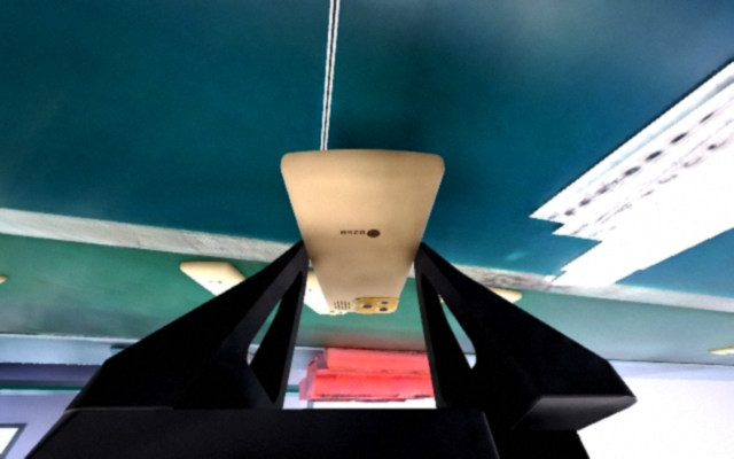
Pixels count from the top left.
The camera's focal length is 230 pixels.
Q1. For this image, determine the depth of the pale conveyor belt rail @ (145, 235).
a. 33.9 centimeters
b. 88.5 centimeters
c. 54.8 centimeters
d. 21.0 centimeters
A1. d

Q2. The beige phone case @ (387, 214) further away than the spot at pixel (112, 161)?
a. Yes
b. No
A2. b

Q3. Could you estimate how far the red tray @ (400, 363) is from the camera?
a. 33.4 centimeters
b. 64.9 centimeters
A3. b

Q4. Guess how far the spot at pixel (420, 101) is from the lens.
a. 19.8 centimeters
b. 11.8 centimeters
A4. b

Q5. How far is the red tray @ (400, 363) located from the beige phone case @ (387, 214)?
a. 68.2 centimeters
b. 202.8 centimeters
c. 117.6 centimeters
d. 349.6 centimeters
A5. a

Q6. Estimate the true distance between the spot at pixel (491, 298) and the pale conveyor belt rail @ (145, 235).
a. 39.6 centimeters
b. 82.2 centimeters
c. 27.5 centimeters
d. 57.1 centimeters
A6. c

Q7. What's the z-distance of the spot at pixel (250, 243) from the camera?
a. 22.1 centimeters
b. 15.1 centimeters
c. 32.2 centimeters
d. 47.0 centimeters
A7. a

